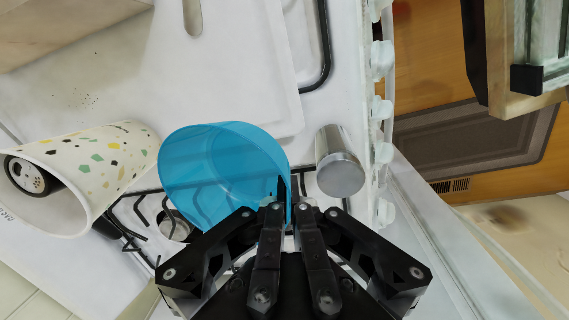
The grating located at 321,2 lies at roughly 0.198 m from the camera.
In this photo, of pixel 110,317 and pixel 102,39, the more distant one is pixel 110,317.
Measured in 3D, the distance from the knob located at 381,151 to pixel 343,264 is 0.229 m.
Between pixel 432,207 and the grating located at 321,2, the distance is 0.536 m.
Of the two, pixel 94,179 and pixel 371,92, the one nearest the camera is pixel 94,179.
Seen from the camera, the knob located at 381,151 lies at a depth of 0.320 m.
